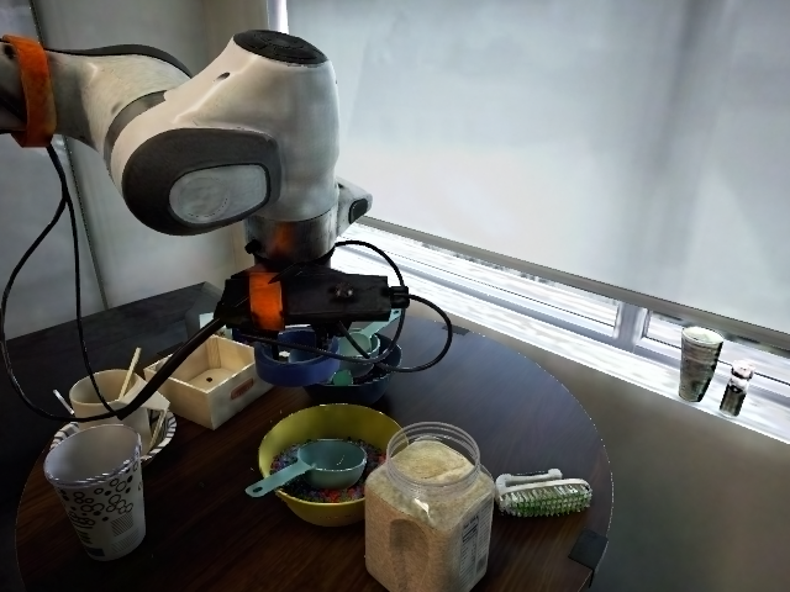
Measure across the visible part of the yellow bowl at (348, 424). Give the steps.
Actual size ≈ 16.8 cm
Edges: (259, 448), (394, 420)
Size in pixels = √((394 − 259)² + (448 − 420)²) = 138 px
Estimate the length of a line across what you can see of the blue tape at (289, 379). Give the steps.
Actual size ≈ 8.4 cm
Edges: (255, 361), (330, 377)
Size in pixels = √((330 − 255)² + (377 − 361)²) = 77 px
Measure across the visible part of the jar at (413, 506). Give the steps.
Actual size ≈ 12.1 cm
Edges: (365, 506), (493, 506)
Size in pixels = 493 − 365 = 128 px
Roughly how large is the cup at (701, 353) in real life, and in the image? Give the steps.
Actual size ≈ 16.2 cm
Edges: (698, 402), (703, 326)
Size in pixels = √((703 − 698)² + (402 − 326)²) = 76 px
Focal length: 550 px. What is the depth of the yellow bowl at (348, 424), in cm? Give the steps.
Depth = focal length × actual size ÷ size in pixels = 550 × 16.8 ÷ 138 = 67.0 cm
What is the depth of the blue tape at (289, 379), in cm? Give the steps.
Depth = focal length × actual size ÷ size in pixels = 550 × 8.4 ÷ 77 = 60.0 cm
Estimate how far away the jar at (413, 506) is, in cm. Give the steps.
Depth = focal length × actual size ÷ size in pixels = 550 × 12.1 ÷ 128 = 52.0 cm
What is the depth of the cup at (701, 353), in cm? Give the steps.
Depth = focal length × actual size ÷ size in pixels = 550 × 16.2 ÷ 76 = 117.2 cm
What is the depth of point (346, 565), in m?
0.57
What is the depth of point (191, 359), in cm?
88.1
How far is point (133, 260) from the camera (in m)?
2.03
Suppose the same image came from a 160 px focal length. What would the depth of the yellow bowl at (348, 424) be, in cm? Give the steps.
Depth = focal length × actual size ÷ size in pixels = 160 × 16.8 ÷ 138 = 19.5 cm
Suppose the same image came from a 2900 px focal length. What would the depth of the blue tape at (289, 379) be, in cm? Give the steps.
Depth = focal length × actual size ÷ size in pixels = 2900 × 8.4 ÷ 77 = 316.4 cm
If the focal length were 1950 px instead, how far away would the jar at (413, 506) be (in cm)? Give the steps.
Depth = focal length × actual size ÷ size in pixels = 1950 × 12.1 ÷ 128 = 184.3 cm
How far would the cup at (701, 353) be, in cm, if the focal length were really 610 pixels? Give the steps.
Depth = focal length × actual size ÷ size in pixels = 610 × 16.2 ÷ 76 = 130.0 cm
